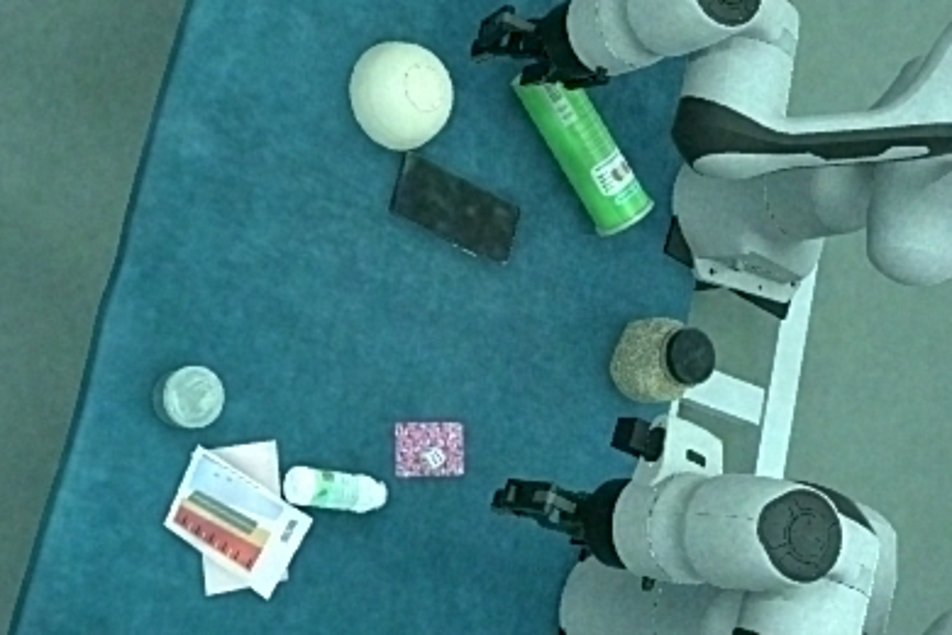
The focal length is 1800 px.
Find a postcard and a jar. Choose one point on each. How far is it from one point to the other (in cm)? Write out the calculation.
Postcard: at (218, 523), depth ≈ 174.7 cm
Jar: at (643, 372), depth ≈ 200.1 cm
Offset in the image plane ≈ 45.2 cm
Depth offset = 200.1 - 174.7 = 25.4 cm
Total distance = √(offset in the image plane² + depth offset²) = √(45.2² + 25.4²) = 51.8 cm
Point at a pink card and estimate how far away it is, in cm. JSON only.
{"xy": [450, 443], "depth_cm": 191.2}
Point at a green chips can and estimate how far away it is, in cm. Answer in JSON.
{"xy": [611, 203], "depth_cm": 200.0}
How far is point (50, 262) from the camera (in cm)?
243.3
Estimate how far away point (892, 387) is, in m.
3.343
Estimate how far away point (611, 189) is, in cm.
199.5
